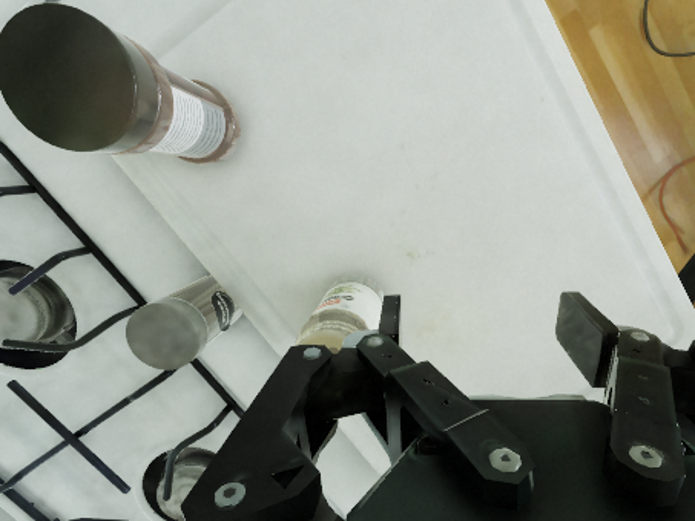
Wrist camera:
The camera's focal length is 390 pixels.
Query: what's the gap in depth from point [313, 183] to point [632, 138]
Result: 837 millimeters
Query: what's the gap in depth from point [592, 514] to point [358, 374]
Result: 54 millimeters
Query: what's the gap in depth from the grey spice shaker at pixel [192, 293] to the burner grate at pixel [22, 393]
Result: 66 millimeters
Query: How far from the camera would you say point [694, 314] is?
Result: 267 millimeters
